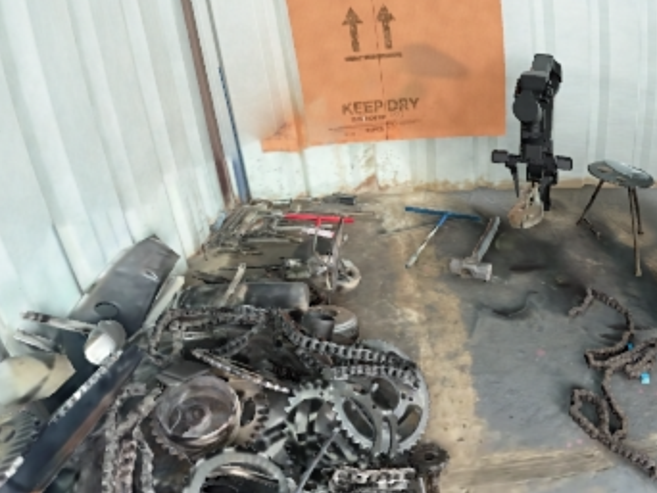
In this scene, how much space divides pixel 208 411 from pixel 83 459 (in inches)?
6.54

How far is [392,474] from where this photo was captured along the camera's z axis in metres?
0.478

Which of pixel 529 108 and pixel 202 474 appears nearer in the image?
pixel 202 474

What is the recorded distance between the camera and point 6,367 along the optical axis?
1.391 ft

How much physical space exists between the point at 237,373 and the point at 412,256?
0.586 m

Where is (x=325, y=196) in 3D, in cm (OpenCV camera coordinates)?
(-0.8, -15.6, 134.7)

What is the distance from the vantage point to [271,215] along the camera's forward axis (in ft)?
4.024

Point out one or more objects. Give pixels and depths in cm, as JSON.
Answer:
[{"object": "rusty chain", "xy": [636, 363], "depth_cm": 58.3}, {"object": "dark grey metal guard", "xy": [145, 258], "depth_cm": 76.3}]

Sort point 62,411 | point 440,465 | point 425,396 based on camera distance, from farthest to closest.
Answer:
point 425,396 > point 440,465 > point 62,411

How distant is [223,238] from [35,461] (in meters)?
0.904

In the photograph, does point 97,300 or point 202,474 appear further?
point 97,300

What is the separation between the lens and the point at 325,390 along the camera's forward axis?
52.4 centimetres

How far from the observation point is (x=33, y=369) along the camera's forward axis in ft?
1.405

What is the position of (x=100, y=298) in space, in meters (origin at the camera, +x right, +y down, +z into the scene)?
(-0.369, 0.082, 0.633)

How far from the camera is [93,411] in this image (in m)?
0.401

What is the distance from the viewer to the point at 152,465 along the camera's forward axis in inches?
16.16

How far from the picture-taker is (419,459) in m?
0.510

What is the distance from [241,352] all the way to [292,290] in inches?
6.22
